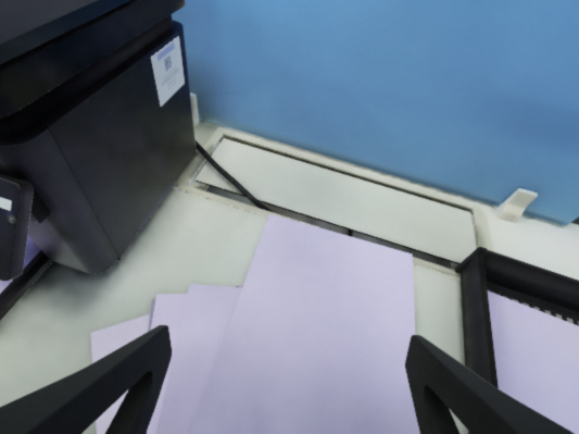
What move in the plane normal to the approach direction makes the tool tip face the point at (219, 411) head-on?
(a) right by 6.5 cm, down by 19.3 cm (b) left by 6.5 cm, up by 19.3 cm (c) right by 6.5 cm, up by 19.3 cm (d) left by 6.5 cm, down by 19.3 cm
Answer: (d)
If the gripper were to line up with the white cable tray lid near (317, 201), would it shift left or right?
(a) right (b) left
Answer: (a)
Between the black power cable near (227, 176) and the point at (11, 10), which sits closer to the tool tip?
(a) the black power cable near (227, 176) (b) the point at (11, 10)
Answer: (b)
Give me the fingertip distance to the point at (129, 215).
(a) 53.9 cm (b) 31.5 cm
Answer: (b)
What depth does the camera see the white cable tray lid near (317, 201) at?
(a) 47.3 cm (b) 89.3 cm
Answer: (a)
would 8.1 cm of forward travel leave the gripper short of the point at (219, 411)
(a) Yes (b) No
Answer: (a)
